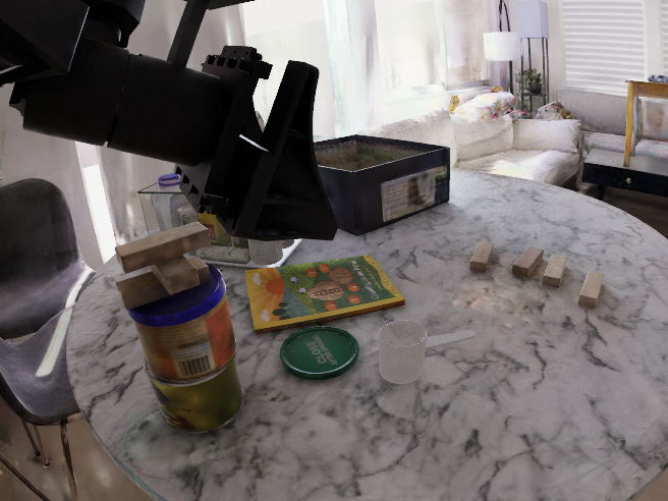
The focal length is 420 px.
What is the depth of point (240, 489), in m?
0.28
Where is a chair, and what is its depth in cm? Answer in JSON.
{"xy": [38, 383], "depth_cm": 81.6}
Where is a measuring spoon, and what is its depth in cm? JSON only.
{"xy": [397, 351], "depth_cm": 36.5}
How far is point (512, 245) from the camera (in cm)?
62.9
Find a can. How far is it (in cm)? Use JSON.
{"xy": [189, 359], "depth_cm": 31.7}
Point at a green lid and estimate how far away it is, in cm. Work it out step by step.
Position in the image: (311, 354)
Endpoints: (279, 352), (359, 352)
Apparent span = 359 - 279 = 80 px
Physical span: about 8.6 cm
Distance from the camera = focal length * physical span / apparent span = 420 * 8.6 / 80 = 45.1 cm
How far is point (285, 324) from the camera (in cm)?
49.1
